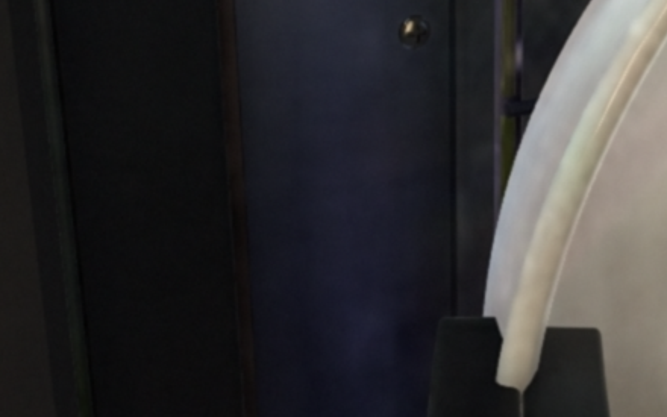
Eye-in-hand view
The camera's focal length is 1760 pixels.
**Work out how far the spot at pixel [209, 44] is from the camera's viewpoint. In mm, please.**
approx. 242 millimeters

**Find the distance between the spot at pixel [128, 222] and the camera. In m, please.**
approx. 0.243 meters

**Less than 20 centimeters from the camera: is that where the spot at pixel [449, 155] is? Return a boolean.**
false

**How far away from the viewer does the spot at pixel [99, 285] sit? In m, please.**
approx. 0.244 meters

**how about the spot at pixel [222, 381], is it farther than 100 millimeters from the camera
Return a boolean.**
true

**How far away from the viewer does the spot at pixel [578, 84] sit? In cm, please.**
approx. 14.6 centimeters

